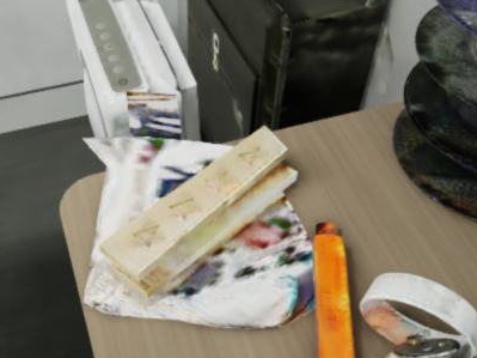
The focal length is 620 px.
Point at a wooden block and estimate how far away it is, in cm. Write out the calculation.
Pixel: (187, 211)
Edge pixels: (117, 276), (283, 144)
Apparent size = √((283 - 117)² + (276 - 144)²) = 212 px
Physical size ≈ 20.6 cm
Distance from the camera = focal length × physical size / apparent size = 620 × 20.6 / 212 = 60.2 cm
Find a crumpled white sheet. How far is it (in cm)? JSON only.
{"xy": [243, 267], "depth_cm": 57.9}
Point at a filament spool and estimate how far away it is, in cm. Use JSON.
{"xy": [447, 62], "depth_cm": 57.3}
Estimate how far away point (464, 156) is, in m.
0.58
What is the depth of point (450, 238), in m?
0.60
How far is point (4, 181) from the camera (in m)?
1.58
